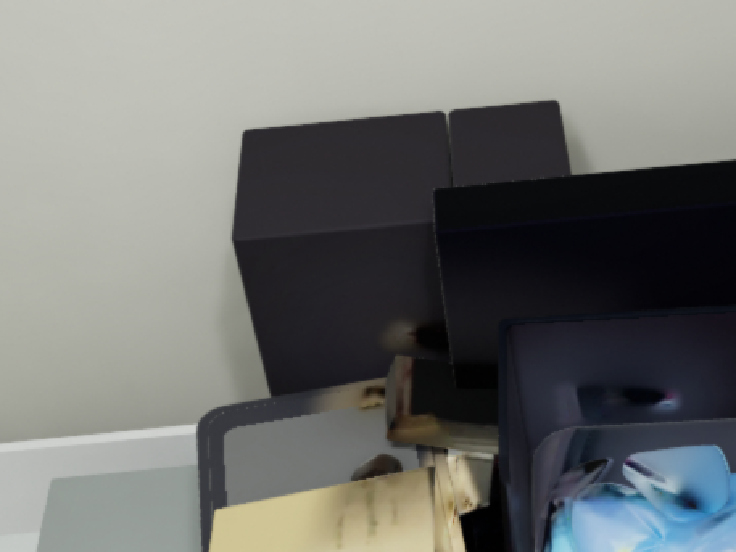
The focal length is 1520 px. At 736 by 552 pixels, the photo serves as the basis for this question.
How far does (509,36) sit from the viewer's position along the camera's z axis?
1979 millimetres

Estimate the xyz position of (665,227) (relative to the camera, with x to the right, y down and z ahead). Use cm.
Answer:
(33.9, -5.6, 171.7)

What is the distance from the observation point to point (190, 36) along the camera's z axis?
6.514ft

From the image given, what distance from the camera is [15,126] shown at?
2.077 m

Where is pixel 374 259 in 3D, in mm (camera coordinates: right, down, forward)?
(9, -20, 1878)

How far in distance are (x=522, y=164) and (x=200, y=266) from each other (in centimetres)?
55.8

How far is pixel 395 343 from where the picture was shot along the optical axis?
77.46 inches

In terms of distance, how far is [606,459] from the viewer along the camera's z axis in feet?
5.710

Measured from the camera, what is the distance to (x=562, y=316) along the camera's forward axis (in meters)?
1.780

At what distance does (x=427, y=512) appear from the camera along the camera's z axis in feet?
5.531

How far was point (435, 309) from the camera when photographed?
1930 mm

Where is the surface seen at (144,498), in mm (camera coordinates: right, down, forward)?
(-323, 323, 2240)

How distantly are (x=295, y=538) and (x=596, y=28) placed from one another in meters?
0.773

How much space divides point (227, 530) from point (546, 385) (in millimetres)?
423

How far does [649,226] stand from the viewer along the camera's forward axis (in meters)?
1.715
